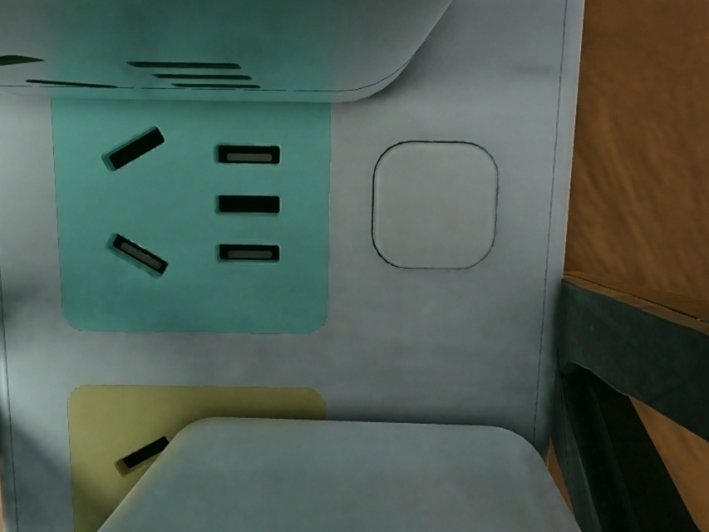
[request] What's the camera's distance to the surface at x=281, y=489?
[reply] 0.063m.
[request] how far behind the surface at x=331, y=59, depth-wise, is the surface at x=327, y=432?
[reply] 0.033m.
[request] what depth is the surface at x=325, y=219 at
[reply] 0.080m.
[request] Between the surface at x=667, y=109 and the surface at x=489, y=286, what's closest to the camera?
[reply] The surface at x=489, y=286.
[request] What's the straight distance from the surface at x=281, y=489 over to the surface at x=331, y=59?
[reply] 0.043m.
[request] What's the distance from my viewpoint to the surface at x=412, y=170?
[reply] 0.078m.
